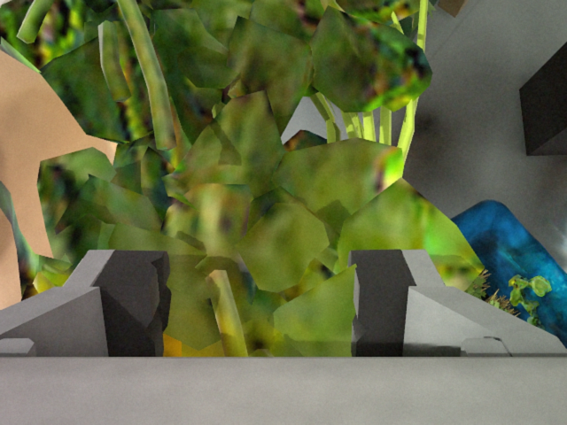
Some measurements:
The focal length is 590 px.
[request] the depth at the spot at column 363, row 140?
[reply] 5.3 in.
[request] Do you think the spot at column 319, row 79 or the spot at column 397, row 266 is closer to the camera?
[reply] The spot at column 397, row 266 is in front.
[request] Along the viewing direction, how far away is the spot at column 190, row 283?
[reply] Roughly 4.9 in from the viewpoint.
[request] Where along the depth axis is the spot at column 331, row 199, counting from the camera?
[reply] About 5.4 in.
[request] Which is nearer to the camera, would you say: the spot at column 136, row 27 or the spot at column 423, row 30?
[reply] The spot at column 136, row 27 is closer.
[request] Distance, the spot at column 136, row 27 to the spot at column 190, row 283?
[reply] Just about 2.5 in.
